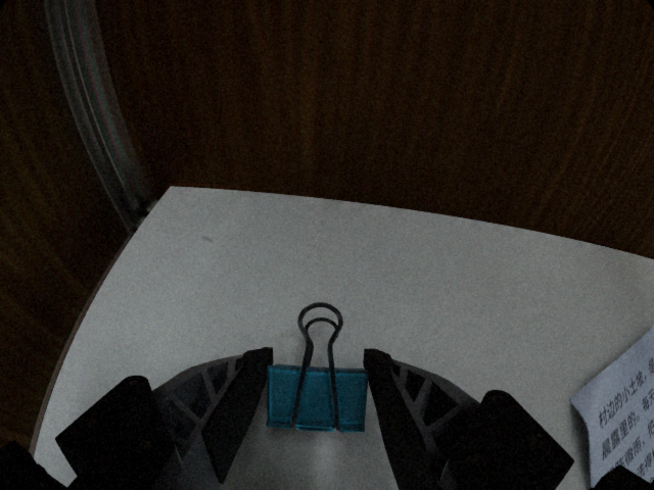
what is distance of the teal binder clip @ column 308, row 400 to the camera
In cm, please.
10.2 cm.
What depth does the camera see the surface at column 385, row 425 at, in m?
0.076 m.
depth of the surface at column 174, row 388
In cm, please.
6.3 cm.
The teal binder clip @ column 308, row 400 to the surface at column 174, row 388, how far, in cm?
5.8 cm.
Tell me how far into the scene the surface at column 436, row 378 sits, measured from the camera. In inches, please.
3.0 in.
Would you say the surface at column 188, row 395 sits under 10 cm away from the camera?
Yes.
